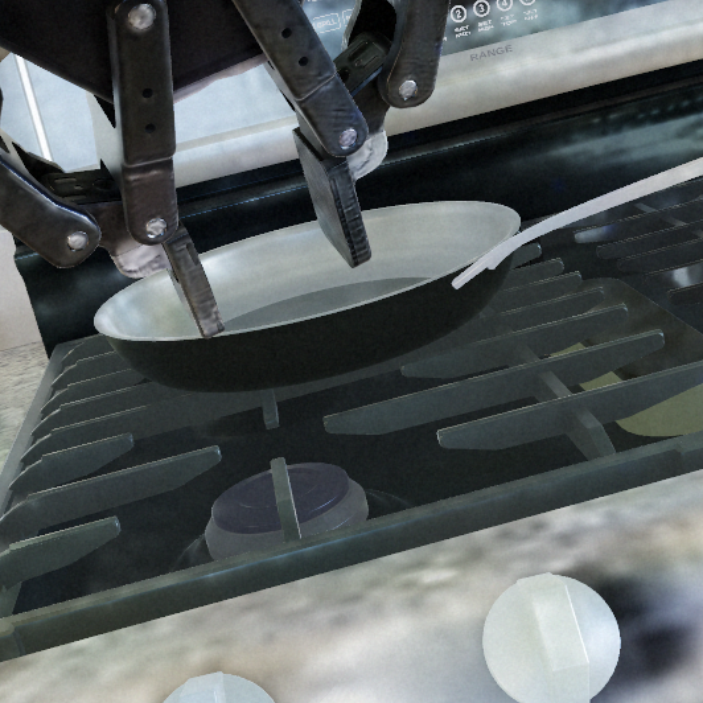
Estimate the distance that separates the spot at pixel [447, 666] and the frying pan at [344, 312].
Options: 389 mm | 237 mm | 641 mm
237 mm
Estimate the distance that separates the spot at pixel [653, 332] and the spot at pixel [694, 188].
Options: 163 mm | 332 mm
332 mm
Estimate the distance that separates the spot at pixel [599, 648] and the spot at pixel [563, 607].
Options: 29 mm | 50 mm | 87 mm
29 mm
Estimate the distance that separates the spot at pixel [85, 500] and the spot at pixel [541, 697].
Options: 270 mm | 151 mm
270 mm
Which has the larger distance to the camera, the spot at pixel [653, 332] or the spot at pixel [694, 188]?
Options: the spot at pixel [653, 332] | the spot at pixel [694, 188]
the spot at pixel [694, 188]
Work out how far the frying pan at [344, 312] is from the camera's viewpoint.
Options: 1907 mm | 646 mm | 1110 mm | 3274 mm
646 mm
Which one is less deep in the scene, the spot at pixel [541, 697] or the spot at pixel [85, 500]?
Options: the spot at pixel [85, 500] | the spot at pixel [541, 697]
the spot at pixel [541, 697]
